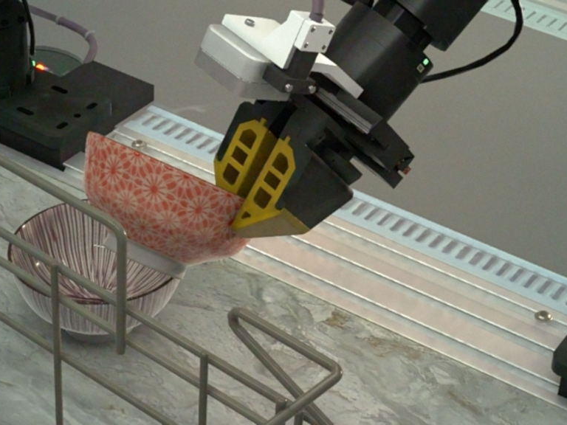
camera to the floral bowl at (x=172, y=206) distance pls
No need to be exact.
Looks like 34 inches.
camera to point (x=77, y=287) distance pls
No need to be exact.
Looks like 41 inches.
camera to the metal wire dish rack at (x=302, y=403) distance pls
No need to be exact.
Looks like 25 inches.
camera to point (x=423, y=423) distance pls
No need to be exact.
Looks like 38 inches.
